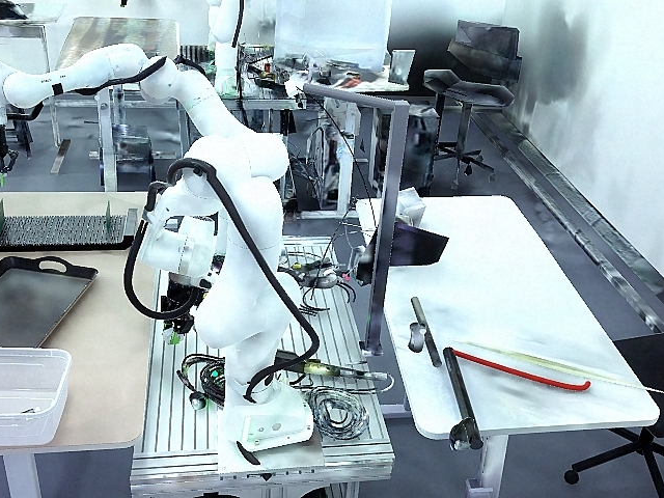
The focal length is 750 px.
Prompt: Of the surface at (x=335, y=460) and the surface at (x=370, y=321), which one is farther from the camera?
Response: The surface at (x=370, y=321) is further away.

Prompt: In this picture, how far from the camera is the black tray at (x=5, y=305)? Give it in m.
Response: It's about 1.95 m away.

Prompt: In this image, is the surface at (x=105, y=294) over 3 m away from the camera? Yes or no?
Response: No.

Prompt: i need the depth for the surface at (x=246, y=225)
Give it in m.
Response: Maybe 1.45 m.

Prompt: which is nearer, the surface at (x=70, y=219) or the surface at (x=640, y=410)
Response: The surface at (x=640, y=410), by the look of it.

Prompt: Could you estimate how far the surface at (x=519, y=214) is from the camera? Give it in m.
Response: Its depth is about 2.74 m.

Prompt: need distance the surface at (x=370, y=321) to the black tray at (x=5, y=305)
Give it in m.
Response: It comes to 0.96 m.

